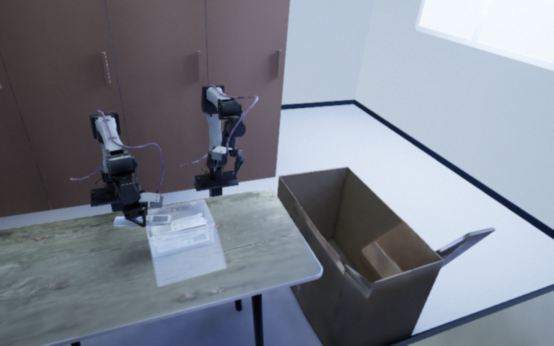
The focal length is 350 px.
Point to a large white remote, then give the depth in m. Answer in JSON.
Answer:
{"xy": [168, 219], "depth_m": 1.313}

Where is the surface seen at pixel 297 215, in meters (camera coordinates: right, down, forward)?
(0.111, 0.229, 1.922)

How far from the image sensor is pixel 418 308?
1.777 m

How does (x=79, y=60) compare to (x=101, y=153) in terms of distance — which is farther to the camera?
(x=101, y=153)

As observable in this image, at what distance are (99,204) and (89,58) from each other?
115.8 centimetres

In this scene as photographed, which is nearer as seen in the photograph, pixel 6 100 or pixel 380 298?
pixel 380 298

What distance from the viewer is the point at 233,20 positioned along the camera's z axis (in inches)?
95.55

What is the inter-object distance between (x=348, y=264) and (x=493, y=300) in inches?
35.91

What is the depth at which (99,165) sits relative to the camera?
2.606 meters

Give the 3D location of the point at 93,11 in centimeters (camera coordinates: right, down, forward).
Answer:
(-109.3, -96.4, 211.1)

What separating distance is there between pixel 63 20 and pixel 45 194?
4.068 ft

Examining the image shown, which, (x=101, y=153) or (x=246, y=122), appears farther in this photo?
(x=246, y=122)

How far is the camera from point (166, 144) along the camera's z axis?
8.901 feet

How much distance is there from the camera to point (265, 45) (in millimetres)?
2595

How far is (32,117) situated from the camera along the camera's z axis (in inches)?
90.00

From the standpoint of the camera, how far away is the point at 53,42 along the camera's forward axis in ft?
6.952

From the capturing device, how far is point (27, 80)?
2169 millimetres

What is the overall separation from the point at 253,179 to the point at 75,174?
4.586ft
